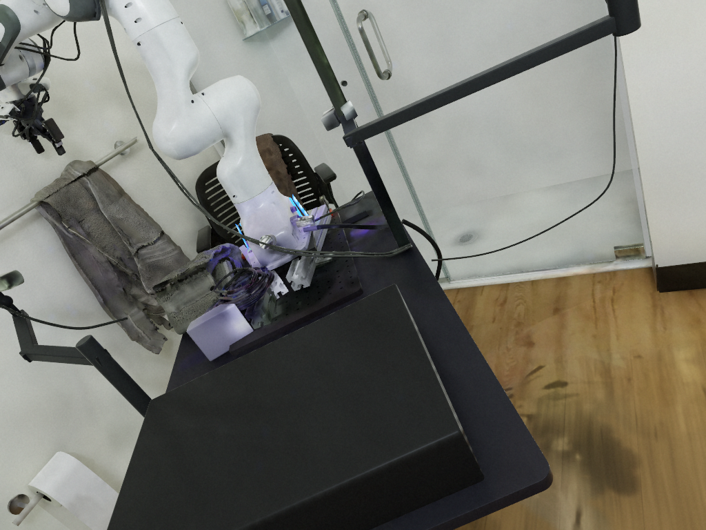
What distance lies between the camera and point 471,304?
1991 mm

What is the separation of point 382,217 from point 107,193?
90.8 centimetres

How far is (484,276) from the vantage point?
2.089 meters

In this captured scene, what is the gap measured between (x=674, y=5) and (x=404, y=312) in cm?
107.9

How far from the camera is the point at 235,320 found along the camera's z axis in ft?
3.271

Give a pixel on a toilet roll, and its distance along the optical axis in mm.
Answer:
(71, 478), 1328 mm

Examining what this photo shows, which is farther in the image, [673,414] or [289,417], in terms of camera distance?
[673,414]

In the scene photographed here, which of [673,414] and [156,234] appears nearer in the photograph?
[673,414]

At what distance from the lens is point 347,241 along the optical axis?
1.178 metres

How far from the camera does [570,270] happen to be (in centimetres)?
188.5

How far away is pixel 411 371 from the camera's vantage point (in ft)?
1.976

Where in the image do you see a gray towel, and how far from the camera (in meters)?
(94, 214), 1.518 meters

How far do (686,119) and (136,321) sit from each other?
68.21 inches

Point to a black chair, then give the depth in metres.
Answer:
[322, 174], 1.831 metres

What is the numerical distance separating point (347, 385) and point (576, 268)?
1.527m

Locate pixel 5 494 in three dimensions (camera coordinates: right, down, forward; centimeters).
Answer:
(-92.8, 61.1, 129.6)

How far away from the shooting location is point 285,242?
110.4cm

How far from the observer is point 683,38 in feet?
3.921

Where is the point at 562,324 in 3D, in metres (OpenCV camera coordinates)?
(0.732, 0.206, 1.700)

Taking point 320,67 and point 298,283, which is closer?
point 320,67

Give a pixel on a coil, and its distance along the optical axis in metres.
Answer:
(245, 273), 1.089 metres
